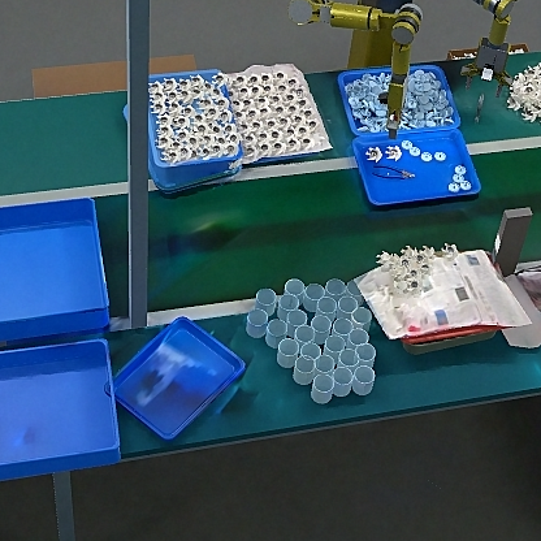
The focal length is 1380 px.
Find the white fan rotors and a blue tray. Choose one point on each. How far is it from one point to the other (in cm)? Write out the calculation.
White fan rotors: at (216, 130), depth: about 391.3 cm
Blue tray: at (416, 187), depth: about 394.1 cm
Difference in the image plane: about 59.4 cm
Depth difference = 394.1 - 391.3 = 2.8 cm
Total distance = sqrt(difference in the image plane^2 + depth difference^2) = sqrt(59.4^2 + 2.8^2) = 59.5 cm
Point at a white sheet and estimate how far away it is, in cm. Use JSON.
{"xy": [323, 139], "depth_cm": 399.0}
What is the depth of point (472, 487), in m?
4.14
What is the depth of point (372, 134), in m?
4.02
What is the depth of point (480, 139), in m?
4.10
